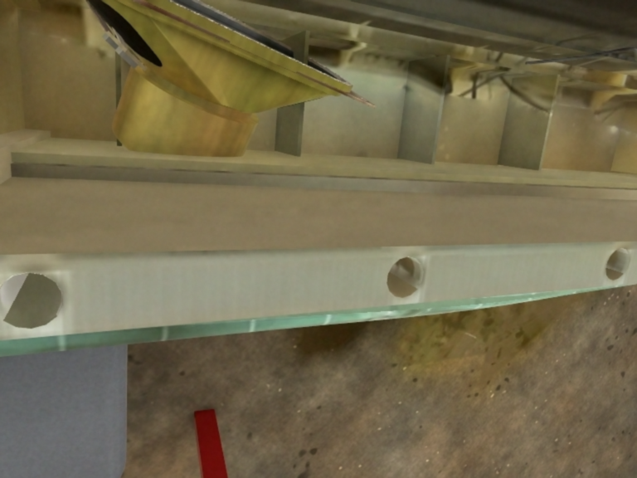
depth to the point at (581, 193)	227 mm
depth of the red bar at (218, 470)	826 mm
closer to viewer the point at (376, 176) vs the point at (347, 31)	the point at (376, 176)
